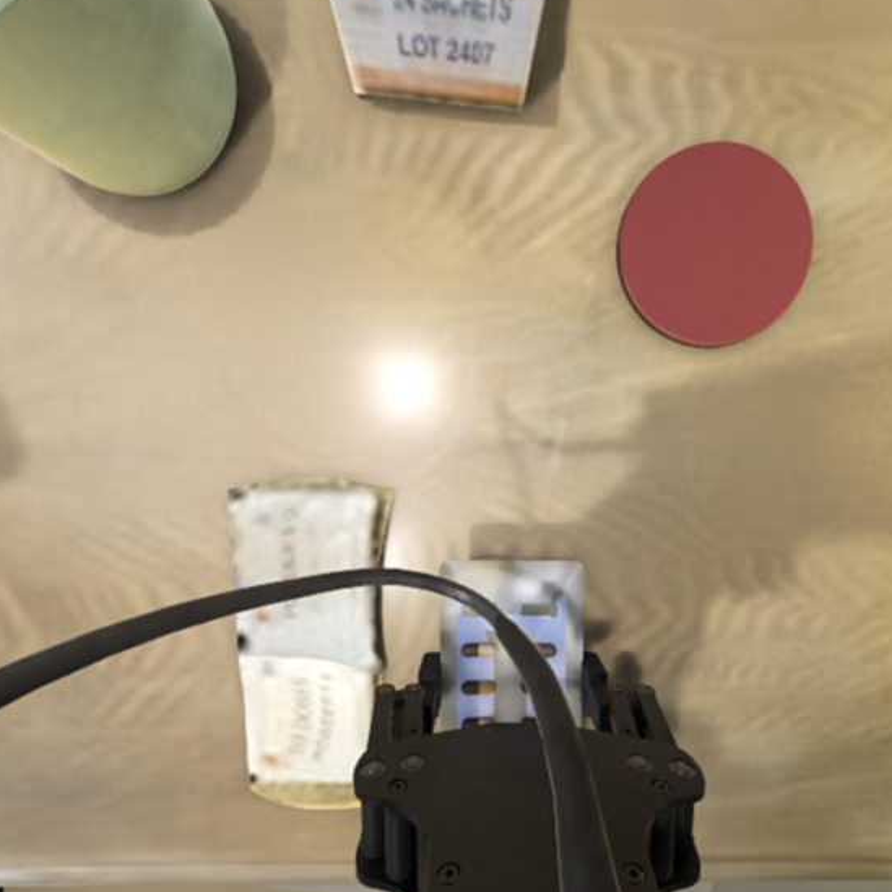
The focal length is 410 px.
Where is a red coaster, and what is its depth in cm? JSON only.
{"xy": [727, 202], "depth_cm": 18.4}
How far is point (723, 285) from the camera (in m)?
0.187
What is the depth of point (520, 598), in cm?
16.8
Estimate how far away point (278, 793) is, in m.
0.211
